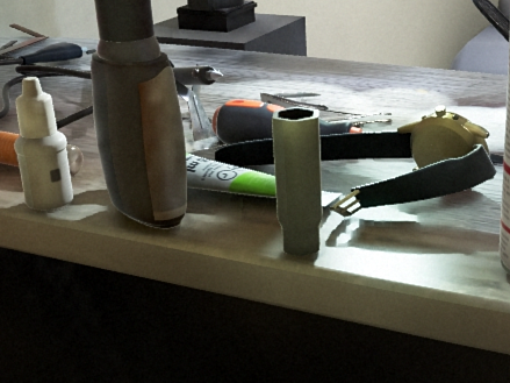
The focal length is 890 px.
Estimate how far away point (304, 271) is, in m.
0.422
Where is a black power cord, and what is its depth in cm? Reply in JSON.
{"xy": [23, 63], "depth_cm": 76.4}
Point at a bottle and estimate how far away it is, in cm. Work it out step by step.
Location: (136, 76)
Endpoints: (129, 42), (150, 226)
Apparent size = sqrt((150 - 129)^2 + (226 - 42)^2) = 185 px
Real size ≈ 9.4 cm
Depth = focal length * real size / apparent size = 890 * 9.4 / 185 = 45.2 cm
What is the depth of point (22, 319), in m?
0.551
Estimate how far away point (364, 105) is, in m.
0.663
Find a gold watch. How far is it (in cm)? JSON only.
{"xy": [462, 165], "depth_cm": 46.8}
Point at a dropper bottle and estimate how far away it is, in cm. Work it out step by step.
Location: (36, 164)
Endpoints: (39, 138), (48, 209)
Apparent size = sqrt((48 - 39)^2 + (209 - 138)^2) = 72 px
Real size ≈ 4.0 cm
Depth = focal length * real size / apparent size = 890 * 4.0 / 72 = 49.4 cm
